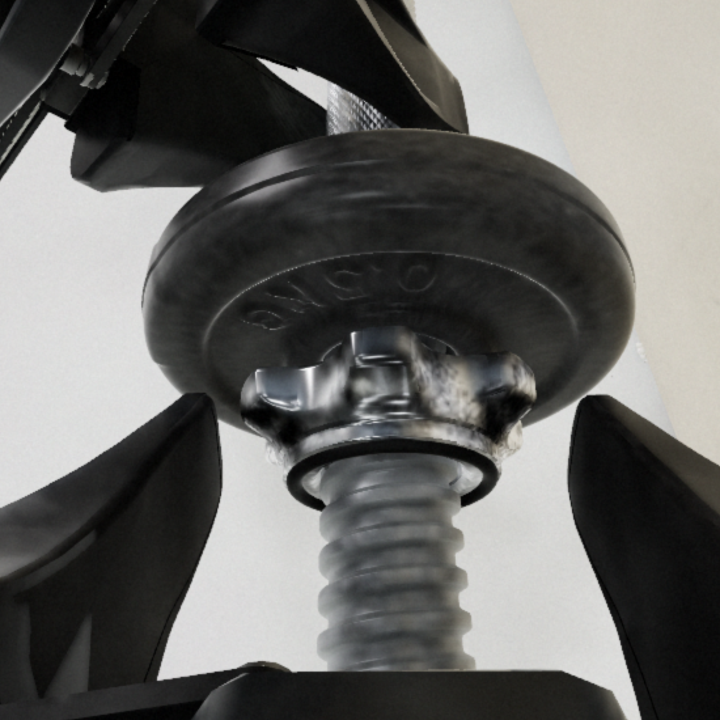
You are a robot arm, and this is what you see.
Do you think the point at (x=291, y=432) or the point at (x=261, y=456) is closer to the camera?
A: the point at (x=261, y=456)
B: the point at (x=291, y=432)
B
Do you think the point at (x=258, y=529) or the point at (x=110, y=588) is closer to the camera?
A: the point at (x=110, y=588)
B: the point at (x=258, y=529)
A
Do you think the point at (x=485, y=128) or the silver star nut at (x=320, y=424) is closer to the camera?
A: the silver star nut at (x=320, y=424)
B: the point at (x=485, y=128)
A
